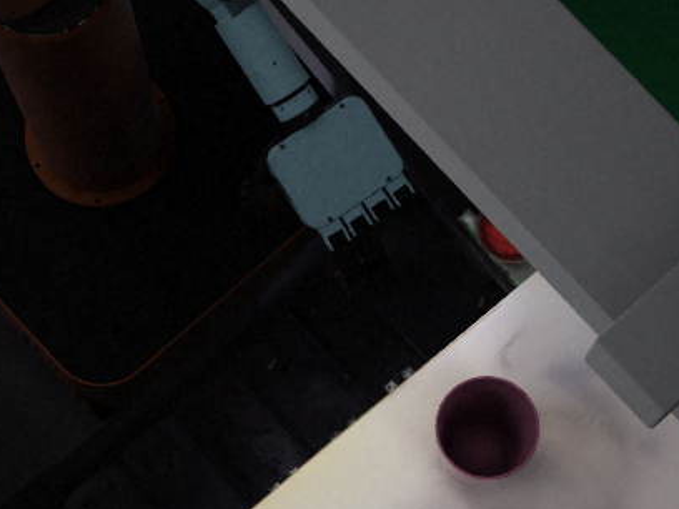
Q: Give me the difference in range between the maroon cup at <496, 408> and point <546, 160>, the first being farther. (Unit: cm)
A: 70 centimetres.
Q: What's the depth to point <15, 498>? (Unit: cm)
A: 212 centimetres.
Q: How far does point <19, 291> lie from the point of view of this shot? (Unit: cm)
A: 267 centimetres.
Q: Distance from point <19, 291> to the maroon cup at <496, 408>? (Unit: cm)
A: 120 centimetres.
